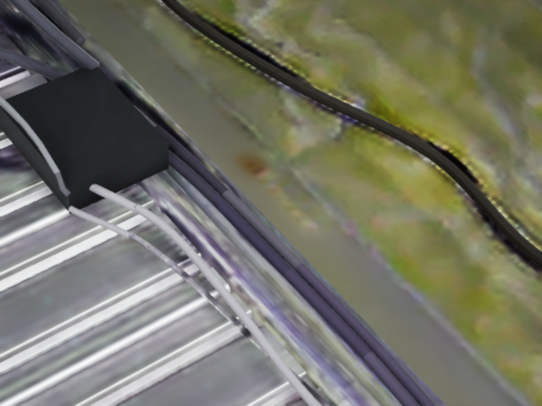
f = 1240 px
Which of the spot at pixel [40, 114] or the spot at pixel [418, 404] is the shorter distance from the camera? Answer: The spot at pixel [418, 404].
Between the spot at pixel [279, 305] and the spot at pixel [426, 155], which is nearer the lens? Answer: The spot at pixel [279, 305].
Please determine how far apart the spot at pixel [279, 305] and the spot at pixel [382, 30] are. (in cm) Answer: Around 34.5 cm.
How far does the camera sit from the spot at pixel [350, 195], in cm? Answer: Around 74.3 cm.
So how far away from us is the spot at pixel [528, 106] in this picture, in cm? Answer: Around 80.7 cm.
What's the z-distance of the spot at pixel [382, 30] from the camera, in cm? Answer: Around 85.1 cm.
